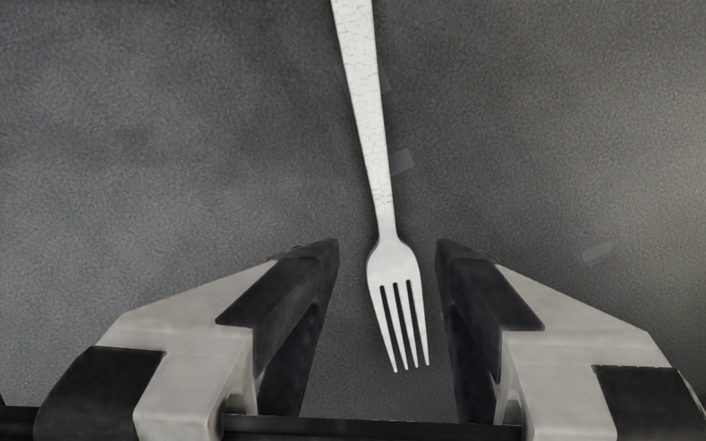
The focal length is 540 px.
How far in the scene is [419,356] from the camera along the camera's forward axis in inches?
11.93

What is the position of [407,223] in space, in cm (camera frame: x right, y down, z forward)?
(2.7, 0.2, 26.3)

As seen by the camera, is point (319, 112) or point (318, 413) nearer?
point (319, 112)

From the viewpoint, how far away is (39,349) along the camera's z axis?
26.4 cm

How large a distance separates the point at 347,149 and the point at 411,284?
78 mm

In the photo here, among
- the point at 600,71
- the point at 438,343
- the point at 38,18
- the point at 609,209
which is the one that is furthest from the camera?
the point at 438,343

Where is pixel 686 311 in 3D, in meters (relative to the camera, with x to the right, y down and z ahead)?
(0.197, 0.054, 0.318)

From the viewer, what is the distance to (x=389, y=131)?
0.787ft

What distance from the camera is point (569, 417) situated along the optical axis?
0.075 meters

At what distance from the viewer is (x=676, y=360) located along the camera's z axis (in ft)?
1.101

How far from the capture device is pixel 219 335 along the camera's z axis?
9.0 cm

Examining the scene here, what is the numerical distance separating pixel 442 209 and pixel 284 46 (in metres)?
0.106

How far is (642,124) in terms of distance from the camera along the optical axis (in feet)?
0.843

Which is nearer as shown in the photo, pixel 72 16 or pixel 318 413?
pixel 72 16

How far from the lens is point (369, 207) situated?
256 millimetres

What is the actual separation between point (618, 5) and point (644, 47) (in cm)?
2.5

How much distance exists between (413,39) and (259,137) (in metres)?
0.077

